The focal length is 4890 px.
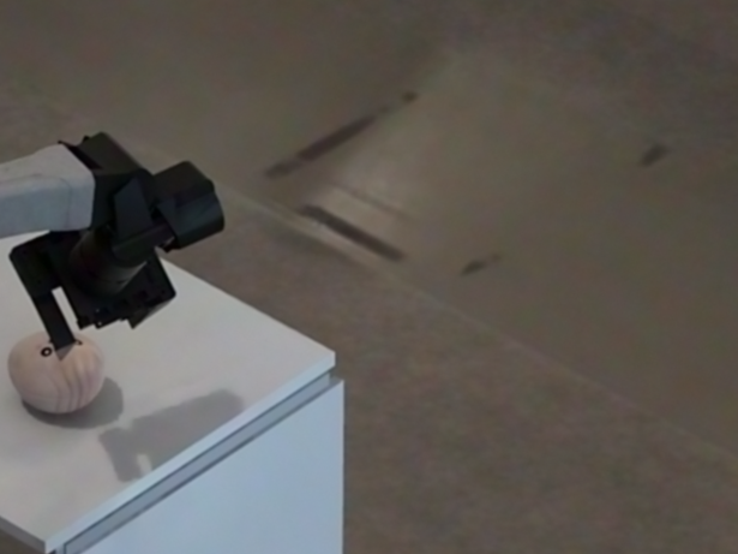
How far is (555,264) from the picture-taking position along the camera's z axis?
6.06 metres

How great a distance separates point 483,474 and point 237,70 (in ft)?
2.99

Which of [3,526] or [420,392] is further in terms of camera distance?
[420,392]

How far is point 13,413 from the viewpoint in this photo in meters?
4.58

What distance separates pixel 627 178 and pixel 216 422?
5.686 feet

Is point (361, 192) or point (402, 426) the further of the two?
point (361, 192)

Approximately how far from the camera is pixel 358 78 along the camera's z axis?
20.990 ft

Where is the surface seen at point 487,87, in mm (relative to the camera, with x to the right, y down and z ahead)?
(155, -248, 6384)

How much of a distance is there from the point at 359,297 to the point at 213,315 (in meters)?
1.30

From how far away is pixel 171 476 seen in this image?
4.53m

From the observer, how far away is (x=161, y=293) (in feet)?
14.54

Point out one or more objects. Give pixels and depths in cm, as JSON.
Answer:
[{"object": "pink dumpling toy", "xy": [40, 375], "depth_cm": 453.2}]

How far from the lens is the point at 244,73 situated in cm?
640.5

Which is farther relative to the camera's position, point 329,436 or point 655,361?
point 655,361

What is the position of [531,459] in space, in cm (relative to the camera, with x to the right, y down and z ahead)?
(19.0, 21.4, 573.7)

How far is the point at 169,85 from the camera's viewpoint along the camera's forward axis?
638.0cm

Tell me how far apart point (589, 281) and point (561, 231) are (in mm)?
113

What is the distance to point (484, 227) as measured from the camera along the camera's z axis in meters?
6.12
